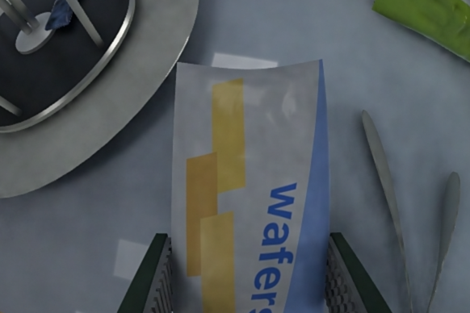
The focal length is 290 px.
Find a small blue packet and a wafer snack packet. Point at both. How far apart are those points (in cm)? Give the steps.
Small blue packet: pixel (58, 21), depth ~ 16.4 cm
Wafer snack packet: pixel (222, 148), depth ~ 10.1 cm
Offset in the image plane ~ 17.7 cm
Depth offset = 16.4 - 10.1 = 6.3 cm
Straight-line distance = sqrt(offset in the image plane**2 + depth offset**2) = sqrt(17.7**2 + 6.3**2) = 18.8 cm
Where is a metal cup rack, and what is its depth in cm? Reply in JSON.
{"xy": [22, 68], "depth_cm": 16.7}
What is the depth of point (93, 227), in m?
0.174
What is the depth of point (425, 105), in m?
0.184
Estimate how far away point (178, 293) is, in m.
0.100
